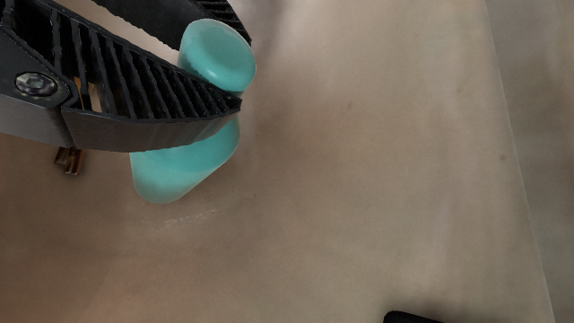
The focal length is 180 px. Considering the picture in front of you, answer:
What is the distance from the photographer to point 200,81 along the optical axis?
0.208 feet

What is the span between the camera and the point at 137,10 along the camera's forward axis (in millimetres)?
73

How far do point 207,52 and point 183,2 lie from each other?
26 mm

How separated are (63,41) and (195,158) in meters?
0.06

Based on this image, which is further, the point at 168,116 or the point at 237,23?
the point at 237,23

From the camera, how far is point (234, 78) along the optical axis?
6.8 cm

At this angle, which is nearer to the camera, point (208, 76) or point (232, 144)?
point (208, 76)

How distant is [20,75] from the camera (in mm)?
37

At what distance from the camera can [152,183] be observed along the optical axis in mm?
142

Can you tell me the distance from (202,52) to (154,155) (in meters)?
0.06

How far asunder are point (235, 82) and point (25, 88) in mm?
48

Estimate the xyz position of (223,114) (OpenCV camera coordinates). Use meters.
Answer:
(-0.023, -0.017, 0.066)

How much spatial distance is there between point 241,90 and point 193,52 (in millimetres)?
20

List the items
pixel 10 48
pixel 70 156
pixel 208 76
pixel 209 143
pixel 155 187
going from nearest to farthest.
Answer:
pixel 10 48 → pixel 208 76 → pixel 209 143 → pixel 155 187 → pixel 70 156

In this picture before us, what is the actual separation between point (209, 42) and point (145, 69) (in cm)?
2.3

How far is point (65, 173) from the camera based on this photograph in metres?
0.24

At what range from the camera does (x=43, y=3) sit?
0.04 metres

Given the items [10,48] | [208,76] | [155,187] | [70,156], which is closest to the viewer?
[10,48]

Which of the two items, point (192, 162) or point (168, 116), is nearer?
point (168, 116)

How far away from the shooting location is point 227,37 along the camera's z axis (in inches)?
2.75

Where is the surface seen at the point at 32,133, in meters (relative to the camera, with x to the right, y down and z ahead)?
(-0.067, -0.007, 0.049)

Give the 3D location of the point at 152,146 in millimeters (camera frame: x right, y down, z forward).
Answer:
(-49, -5, 68)

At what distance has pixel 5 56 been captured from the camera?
3.6cm
